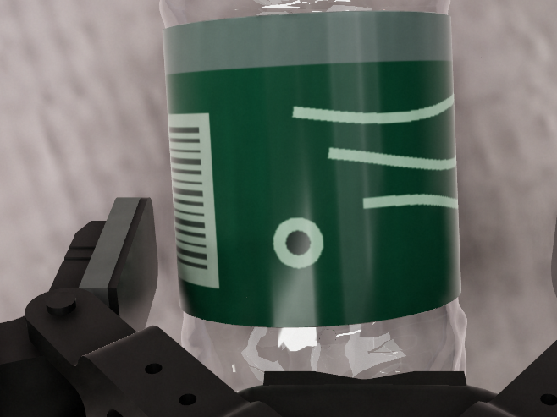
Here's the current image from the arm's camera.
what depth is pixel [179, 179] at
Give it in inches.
7.6 in
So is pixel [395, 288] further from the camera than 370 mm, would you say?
no
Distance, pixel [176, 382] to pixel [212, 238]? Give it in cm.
4.9 cm
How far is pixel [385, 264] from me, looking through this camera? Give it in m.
0.179 m
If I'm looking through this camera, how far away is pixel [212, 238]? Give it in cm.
18.5 cm
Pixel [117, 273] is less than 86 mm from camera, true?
no
